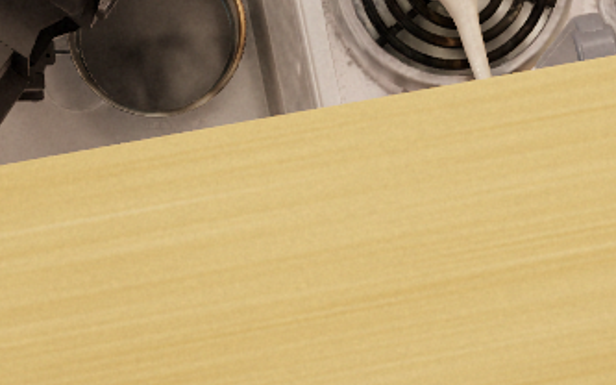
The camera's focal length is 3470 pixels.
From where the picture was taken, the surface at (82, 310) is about 4.5 ft away.
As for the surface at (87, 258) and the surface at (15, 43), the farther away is the surface at (15, 43).
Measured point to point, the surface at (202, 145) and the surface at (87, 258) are 0.2 ft apart.
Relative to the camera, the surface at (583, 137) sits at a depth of 4.5 ft.
